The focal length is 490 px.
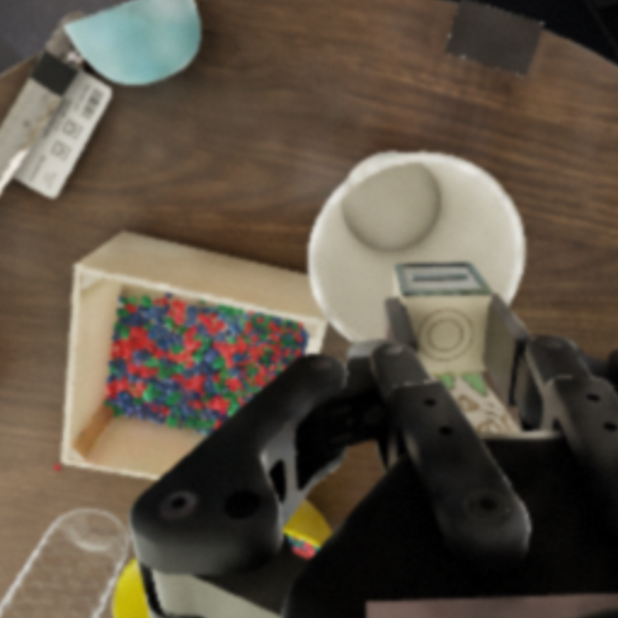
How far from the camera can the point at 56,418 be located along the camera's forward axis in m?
0.385

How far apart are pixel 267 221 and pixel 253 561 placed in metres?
0.250

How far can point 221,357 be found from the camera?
1.118 feet

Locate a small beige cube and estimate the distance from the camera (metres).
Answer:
[439, 289], 0.155 metres

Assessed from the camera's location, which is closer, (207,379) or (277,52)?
(277,52)

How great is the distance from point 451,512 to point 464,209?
0.676ft

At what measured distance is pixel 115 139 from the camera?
0.296 m

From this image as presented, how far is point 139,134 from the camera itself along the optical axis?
11.58 inches

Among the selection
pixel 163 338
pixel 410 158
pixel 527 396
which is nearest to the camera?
pixel 527 396

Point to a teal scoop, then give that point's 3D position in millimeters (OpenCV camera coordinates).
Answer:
(146, 27), at (-69, -124, 220)

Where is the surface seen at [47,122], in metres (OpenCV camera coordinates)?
(-0.143, -0.106, 0.288)

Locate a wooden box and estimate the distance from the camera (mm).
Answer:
(110, 451), 330 mm

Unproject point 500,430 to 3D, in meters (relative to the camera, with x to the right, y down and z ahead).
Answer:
(0.101, 0.062, 0.249)

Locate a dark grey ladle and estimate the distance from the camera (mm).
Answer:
(49, 98), 276 mm

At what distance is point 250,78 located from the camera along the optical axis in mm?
276

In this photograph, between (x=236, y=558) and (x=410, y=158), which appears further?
(x=410, y=158)

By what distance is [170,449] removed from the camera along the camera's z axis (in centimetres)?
34.2

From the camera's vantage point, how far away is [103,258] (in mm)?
277

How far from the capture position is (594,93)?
0.264 metres

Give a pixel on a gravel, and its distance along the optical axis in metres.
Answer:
(122, 350), 0.344 metres

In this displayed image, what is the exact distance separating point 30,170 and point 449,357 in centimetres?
26.1

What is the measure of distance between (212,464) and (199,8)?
258 mm
